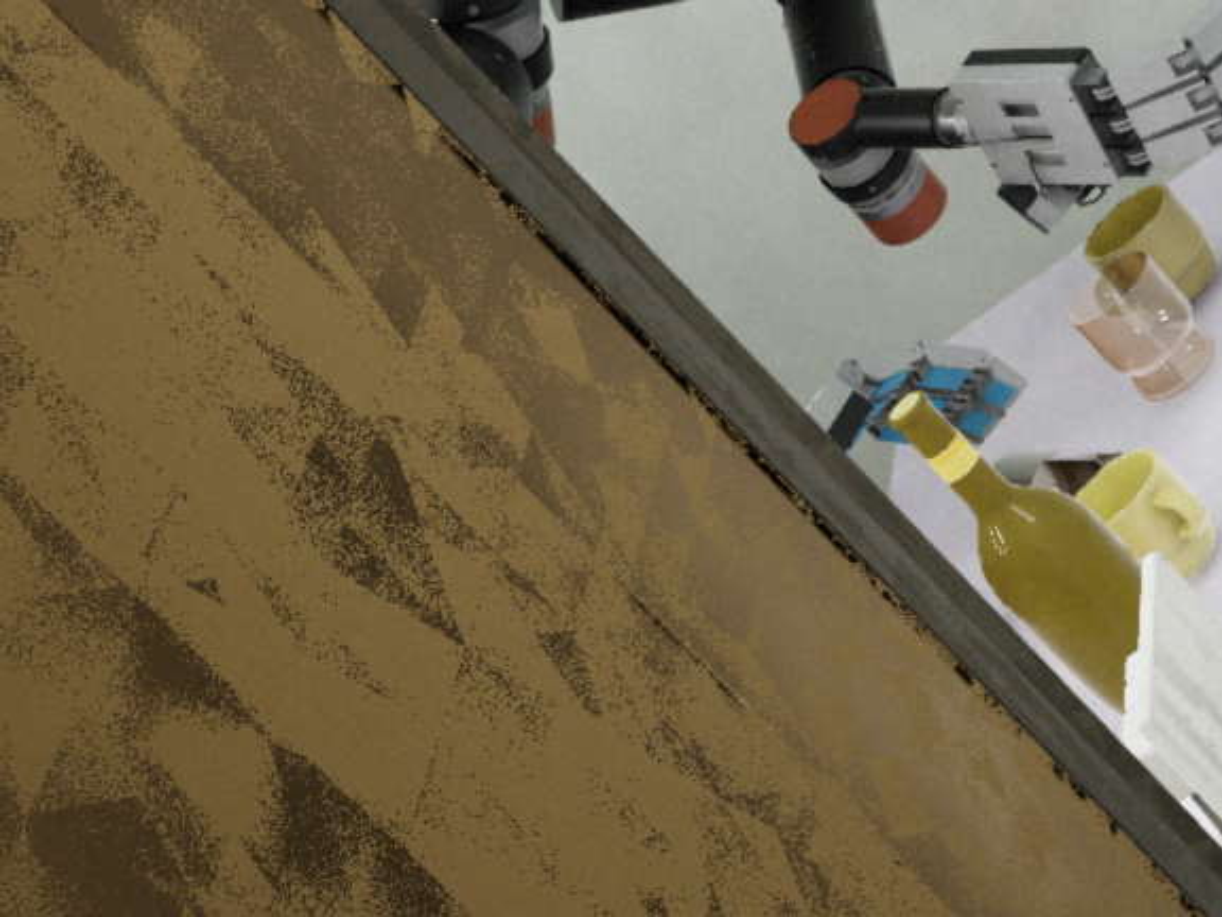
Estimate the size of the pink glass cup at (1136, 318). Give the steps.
Physical size: about 11.7 cm
Edges: (1095, 274), (1197, 383)
Apparent size = sqrt((1197 - 1095)^2 + (383 - 274)^2) = 149 px
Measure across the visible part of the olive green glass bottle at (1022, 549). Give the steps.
Physical size: about 7.9 cm
Edges: (988, 584), (1074, 498)
Apparent size = sqrt((1074 - 988)^2 + (584 - 498)^2) = 122 px
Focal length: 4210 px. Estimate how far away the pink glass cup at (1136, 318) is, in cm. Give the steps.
Depth = focal length * physical size / apparent size = 4210 * 11.7 / 149 = 330.6 cm
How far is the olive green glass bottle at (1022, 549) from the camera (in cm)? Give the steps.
Depth = focal length * physical size / apparent size = 4210 * 7.9 / 122 = 272.6 cm
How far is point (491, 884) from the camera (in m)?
1.409
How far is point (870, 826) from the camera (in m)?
1.655
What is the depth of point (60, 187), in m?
1.441
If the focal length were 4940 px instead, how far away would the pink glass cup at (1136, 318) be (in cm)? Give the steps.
Depth = focal length * physical size / apparent size = 4940 * 11.7 / 149 = 387.9 cm
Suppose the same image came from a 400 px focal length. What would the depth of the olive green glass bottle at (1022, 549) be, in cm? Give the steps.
Depth = focal length * physical size / apparent size = 400 * 7.9 / 122 = 25.9 cm
